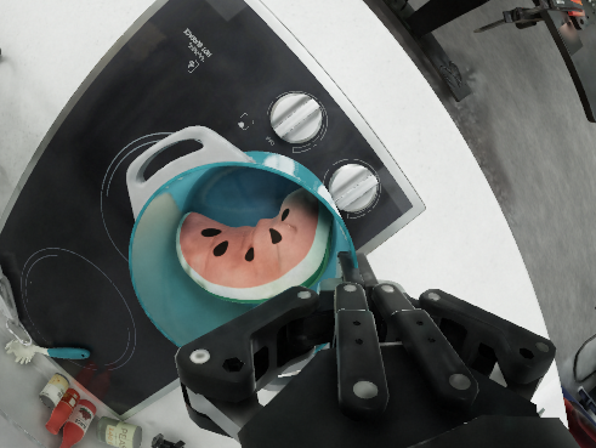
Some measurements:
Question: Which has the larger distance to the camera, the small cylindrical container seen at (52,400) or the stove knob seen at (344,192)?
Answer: The small cylindrical container is deeper.

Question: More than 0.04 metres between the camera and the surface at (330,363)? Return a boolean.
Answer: true

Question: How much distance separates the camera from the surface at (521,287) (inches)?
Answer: It's 12.6 inches away.

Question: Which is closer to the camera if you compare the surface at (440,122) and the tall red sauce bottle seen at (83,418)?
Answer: The surface at (440,122), it seems.

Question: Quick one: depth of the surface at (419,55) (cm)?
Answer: It's about 102.7 centimetres away.

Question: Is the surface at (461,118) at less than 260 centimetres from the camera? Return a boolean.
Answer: true

